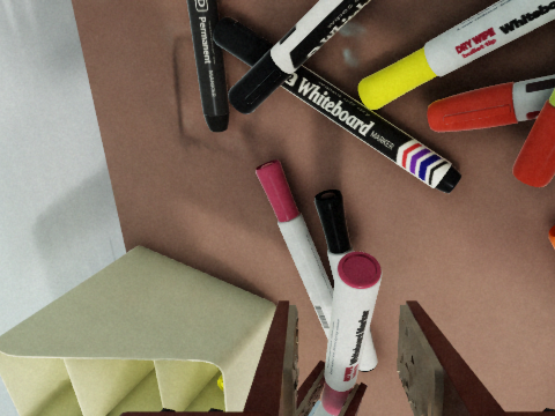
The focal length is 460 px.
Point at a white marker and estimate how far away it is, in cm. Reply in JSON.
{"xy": [361, 289], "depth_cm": 15.6}
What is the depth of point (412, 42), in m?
0.213
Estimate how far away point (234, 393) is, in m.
0.318
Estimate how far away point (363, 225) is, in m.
0.274
